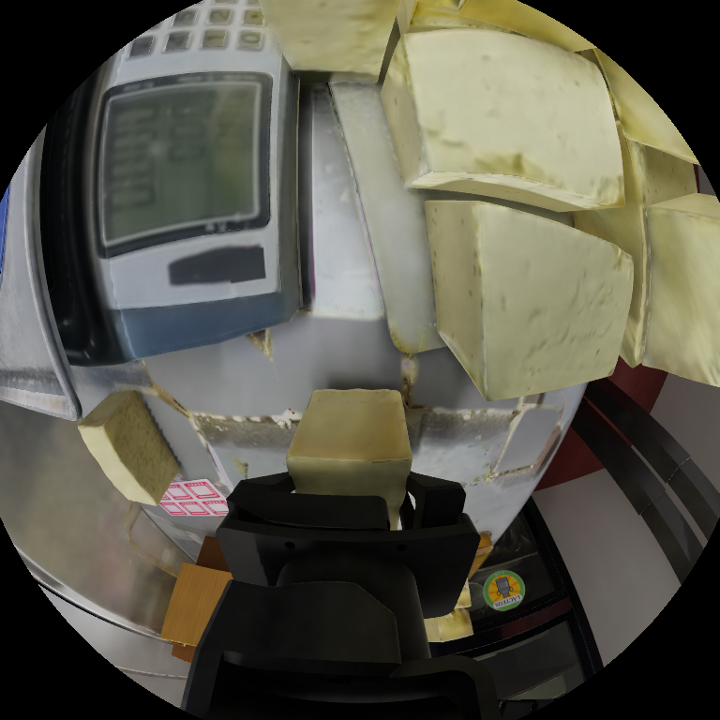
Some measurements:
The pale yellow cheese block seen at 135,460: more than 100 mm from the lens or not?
yes
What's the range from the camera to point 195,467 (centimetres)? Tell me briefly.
The range from the camera to point 195,467 is 26.3 cm.
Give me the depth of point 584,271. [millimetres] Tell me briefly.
The range from the camera to point 584,271 is 98 mm.
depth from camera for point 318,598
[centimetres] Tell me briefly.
In this image, the depth of point 318,598 is roughly 5.2 cm.
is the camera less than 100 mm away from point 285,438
no
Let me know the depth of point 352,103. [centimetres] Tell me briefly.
In this image, the depth of point 352,103 is roughly 11.4 cm.
